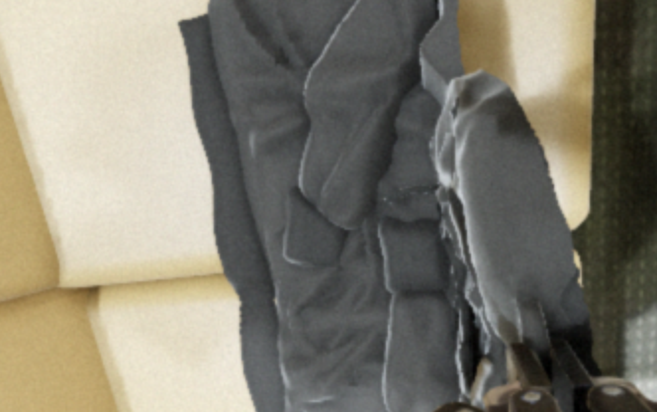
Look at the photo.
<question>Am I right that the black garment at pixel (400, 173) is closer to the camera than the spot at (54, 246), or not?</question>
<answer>Yes.</answer>
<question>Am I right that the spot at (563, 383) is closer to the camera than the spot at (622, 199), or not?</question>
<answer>Yes.</answer>
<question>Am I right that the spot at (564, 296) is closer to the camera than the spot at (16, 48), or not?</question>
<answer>Yes.</answer>
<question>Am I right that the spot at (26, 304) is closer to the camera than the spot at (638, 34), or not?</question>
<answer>Yes.</answer>
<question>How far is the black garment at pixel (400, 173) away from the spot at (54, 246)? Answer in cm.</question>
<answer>32.4 centimetres.</answer>
